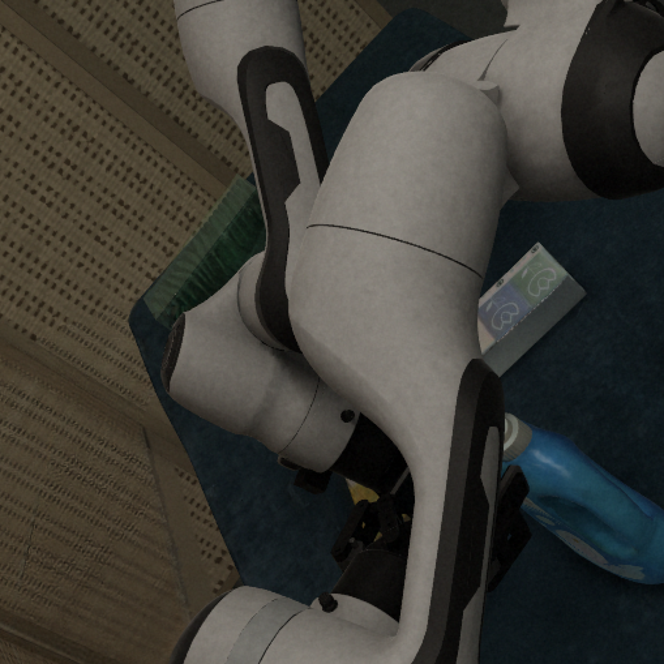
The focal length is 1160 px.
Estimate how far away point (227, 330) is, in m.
1.02
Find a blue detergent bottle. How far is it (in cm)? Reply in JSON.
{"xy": [570, 478], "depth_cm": 91.4}
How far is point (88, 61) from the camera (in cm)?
214.0
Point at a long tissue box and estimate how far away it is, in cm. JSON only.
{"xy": [528, 305], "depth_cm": 127.4}
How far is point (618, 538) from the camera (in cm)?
98.0
